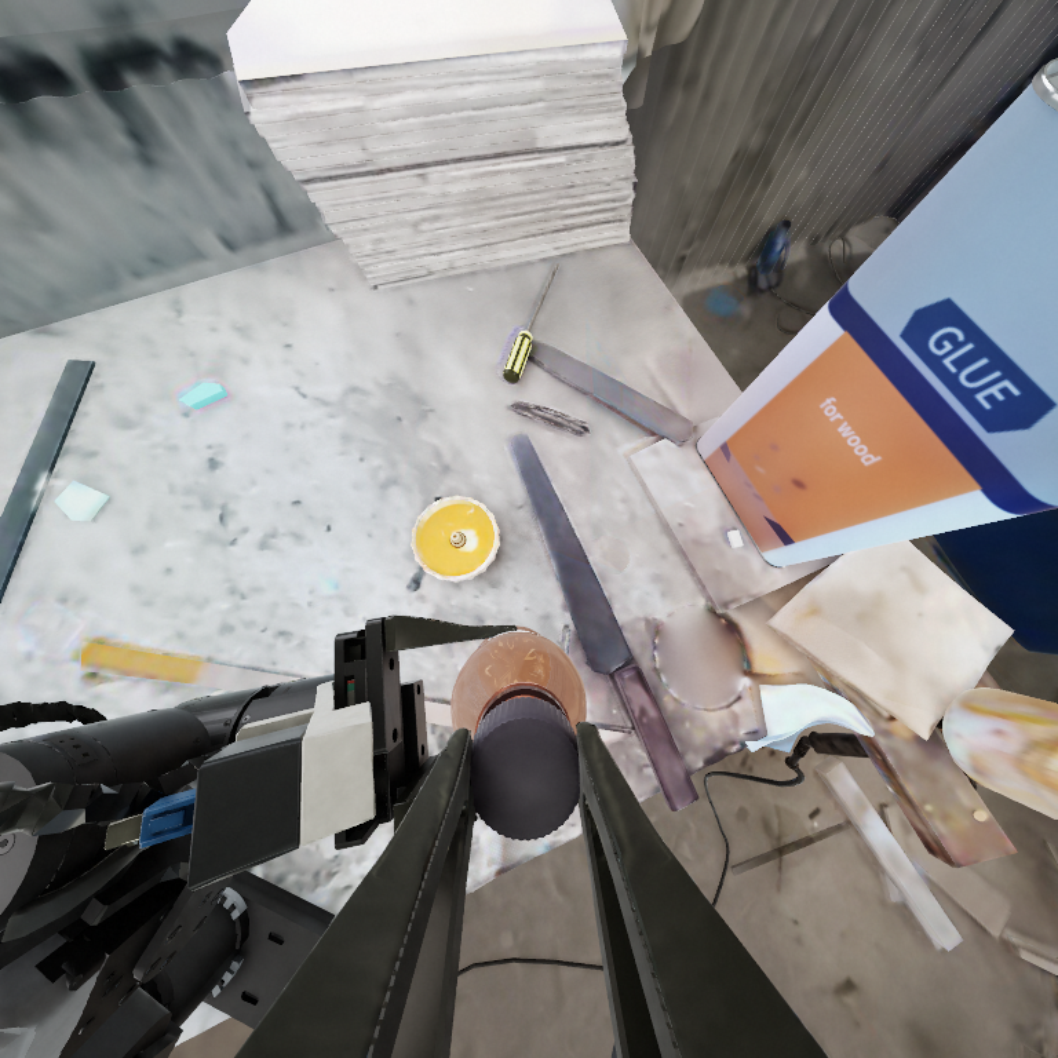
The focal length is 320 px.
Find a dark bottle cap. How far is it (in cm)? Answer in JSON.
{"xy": [510, 743], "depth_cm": 8.2}
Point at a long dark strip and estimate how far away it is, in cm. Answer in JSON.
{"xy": [62, 418], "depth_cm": 44.2}
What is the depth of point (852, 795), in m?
1.169
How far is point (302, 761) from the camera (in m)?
0.101
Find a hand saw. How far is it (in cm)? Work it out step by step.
Location: (590, 610)
Edge pixels: (512, 439), (614, 669)
Apparent size = √((614 − 512)² + (669 − 439)²) = 252 px
Actual size ≈ 30.4 cm
Depth = focal length × actual size ÷ apparent size = 320 × 30.4 ÷ 252 = 38.6 cm
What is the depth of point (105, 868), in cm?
11.3
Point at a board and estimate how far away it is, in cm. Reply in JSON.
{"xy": [711, 564], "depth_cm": 37.5}
